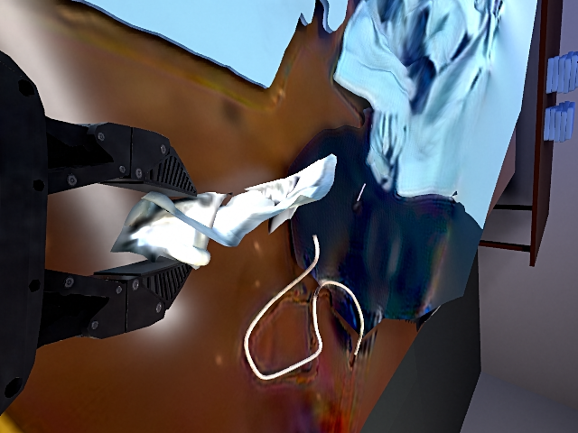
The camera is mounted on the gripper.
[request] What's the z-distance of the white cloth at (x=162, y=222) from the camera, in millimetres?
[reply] 187mm
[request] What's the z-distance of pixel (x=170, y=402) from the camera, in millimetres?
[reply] 272mm
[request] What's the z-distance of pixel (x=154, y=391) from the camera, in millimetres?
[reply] 261mm
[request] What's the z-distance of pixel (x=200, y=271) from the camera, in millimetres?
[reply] 284mm
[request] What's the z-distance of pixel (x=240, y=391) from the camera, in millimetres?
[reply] 331mm
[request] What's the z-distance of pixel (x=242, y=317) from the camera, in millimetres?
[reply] 325mm
